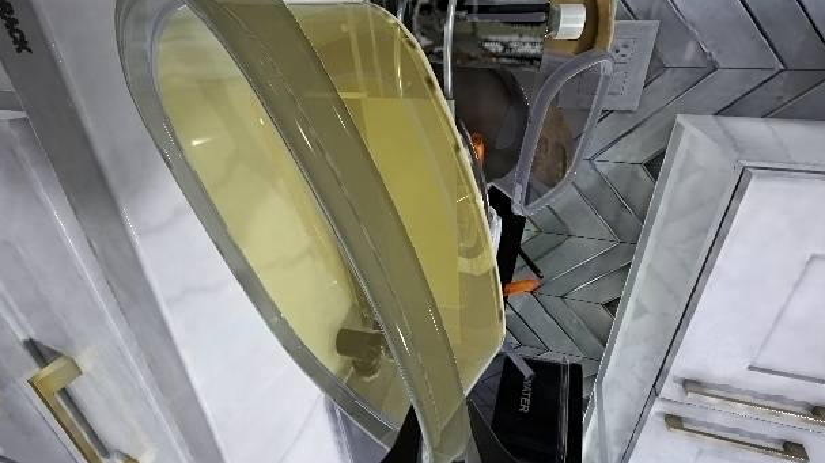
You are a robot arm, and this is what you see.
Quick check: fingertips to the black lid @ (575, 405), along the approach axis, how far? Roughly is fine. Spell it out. ten inches
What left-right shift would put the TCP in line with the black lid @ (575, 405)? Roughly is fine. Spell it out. right: six inches
